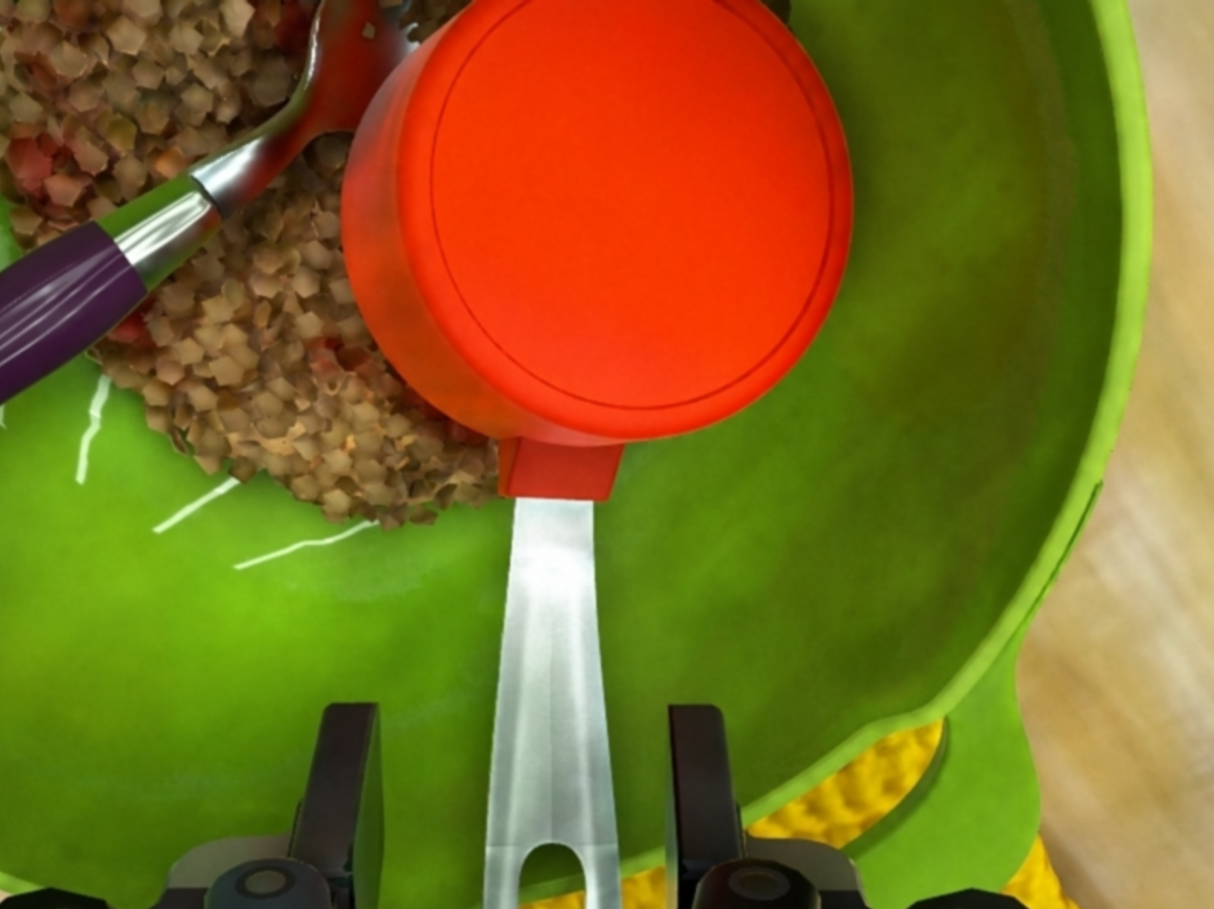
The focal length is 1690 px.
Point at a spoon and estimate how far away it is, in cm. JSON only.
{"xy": [28, 307], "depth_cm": 21.0}
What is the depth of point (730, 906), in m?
0.159
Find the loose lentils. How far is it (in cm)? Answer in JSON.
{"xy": [349, 401], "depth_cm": 26.6}
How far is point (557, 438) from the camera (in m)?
0.219
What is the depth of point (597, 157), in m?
0.205
